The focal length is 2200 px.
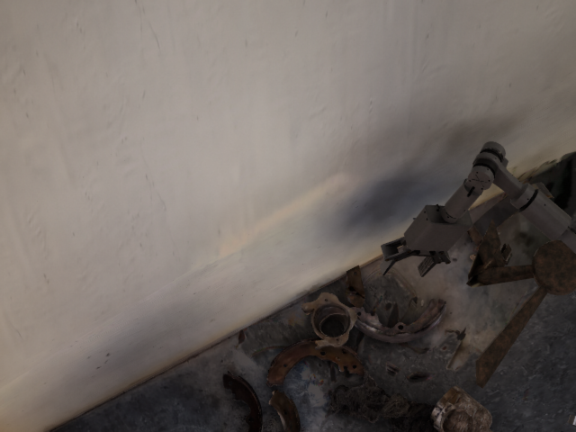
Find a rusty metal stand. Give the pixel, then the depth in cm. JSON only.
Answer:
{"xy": [556, 278], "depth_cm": 435.7}

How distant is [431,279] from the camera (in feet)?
14.969

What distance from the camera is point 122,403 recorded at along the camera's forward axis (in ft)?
14.650

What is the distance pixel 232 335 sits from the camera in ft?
14.824

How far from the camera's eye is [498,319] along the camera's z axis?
4525mm

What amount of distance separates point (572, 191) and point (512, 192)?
1.784 ft

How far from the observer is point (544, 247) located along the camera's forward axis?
4.387m

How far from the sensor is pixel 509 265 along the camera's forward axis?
4.571m

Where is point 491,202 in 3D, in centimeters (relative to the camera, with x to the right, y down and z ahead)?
(42.9, -2.9, 463.0)

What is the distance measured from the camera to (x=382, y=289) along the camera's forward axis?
4.555m

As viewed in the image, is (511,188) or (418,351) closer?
(511,188)

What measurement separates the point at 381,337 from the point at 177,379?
1.388ft

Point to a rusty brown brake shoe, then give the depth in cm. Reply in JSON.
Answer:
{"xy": [240, 384], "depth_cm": 445.4}

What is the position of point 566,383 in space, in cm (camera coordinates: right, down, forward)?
(56.5, 34.0, 446.6)

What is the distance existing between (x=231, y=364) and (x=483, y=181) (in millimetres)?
732

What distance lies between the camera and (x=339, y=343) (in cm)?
445.0

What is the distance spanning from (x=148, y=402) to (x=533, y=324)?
80.4cm

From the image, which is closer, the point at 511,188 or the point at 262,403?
the point at 511,188

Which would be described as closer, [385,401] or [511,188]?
[511,188]
